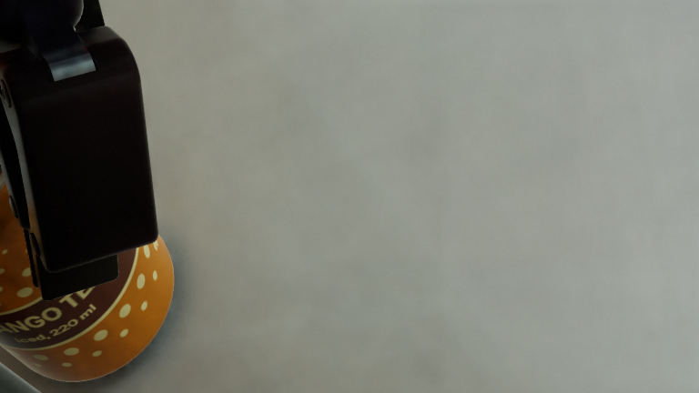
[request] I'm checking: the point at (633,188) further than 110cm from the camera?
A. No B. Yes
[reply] A.
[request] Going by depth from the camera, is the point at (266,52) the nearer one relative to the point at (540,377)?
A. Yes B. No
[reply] B.
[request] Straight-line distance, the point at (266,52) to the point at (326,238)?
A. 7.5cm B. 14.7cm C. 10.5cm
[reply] A.
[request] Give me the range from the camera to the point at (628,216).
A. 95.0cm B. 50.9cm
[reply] B.
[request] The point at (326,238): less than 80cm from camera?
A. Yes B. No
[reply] A.
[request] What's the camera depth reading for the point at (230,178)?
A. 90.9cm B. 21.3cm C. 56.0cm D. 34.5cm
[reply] C.
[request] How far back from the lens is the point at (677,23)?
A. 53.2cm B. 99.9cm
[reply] A.
